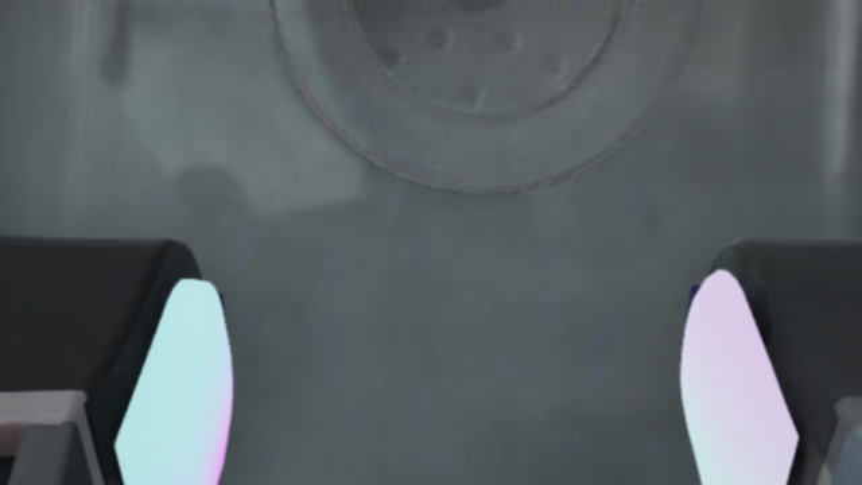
Query: how far ahead along the gripper direction is pixel <240, 175>
Use m.
Result: Around 0.052 m forward.
Query: how much do we shift the wrist sideways to center the fingers on pixel <240, 175>
Use m.
Result: My estimate is 0.029 m to the left.
Query: How far are the pincers' tips from pixel <645, 257>? Use m.
Result: The gap is 0.060 m.
Query: is pixel <667, 217> on the gripper's right side
Result: yes
